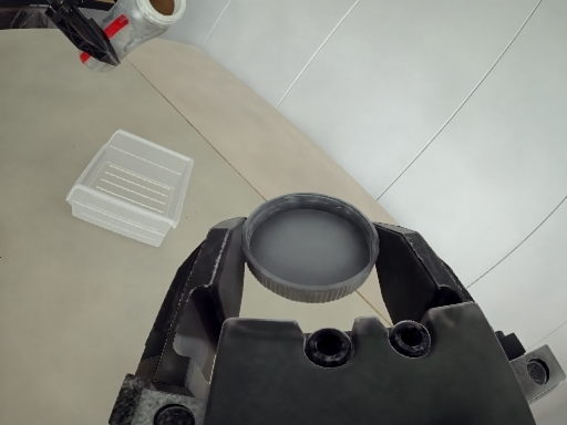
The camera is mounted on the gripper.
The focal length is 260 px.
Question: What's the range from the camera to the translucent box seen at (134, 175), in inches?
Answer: Seen from the camera, the translucent box seen at (134, 175) lies at a depth of 10.1 inches.

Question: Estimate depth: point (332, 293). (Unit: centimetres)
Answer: From the lens, point (332, 293) is about 7.7 centimetres away.

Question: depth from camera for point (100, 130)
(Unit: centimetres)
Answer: The camera sees point (100, 130) at a depth of 26.8 centimetres.

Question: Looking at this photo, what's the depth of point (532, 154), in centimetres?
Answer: Measured from the camera, point (532, 154) is 46.2 centimetres away.

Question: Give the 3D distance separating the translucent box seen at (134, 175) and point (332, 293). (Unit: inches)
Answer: Going straight from the translucent box seen at (134, 175) to point (332, 293) covers 10.3 inches.

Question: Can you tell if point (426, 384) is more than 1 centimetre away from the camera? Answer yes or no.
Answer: Yes

